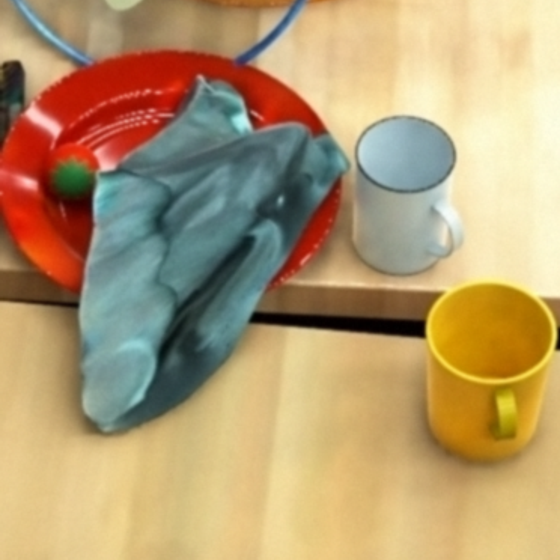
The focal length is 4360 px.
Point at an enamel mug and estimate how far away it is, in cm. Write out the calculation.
Position in the image: (420, 179)
Edges: (407, 116), (407, 275)
Size in pixels = 275 - 116 = 159 px
True size ~ 11.9 cm
Depth = focal length * true size / size in pixels = 4360 * 11.9 / 159 = 326.3 cm
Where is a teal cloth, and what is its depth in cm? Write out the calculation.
Position in the image: (225, 219)
Edges: (93, 203), (255, 306)
Size in pixels = sqrt((255 - 93)**2 + (306 - 203)**2) = 192 px
True size ~ 14.0 cm
Depth = focal length * true size / size in pixels = 4360 * 14.0 / 192 = 317.9 cm
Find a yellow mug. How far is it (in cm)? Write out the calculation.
Position in the image: (485, 383)
Edges: (491, 280), (491, 460)
Size in pixels = 460 - 280 = 180 px
True size ~ 12.9 cm
Depth = focal length * true size / size in pixels = 4360 * 12.9 / 180 = 312.5 cm
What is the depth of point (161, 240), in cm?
311.8
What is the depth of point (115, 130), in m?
3.272
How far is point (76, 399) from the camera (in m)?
3.105
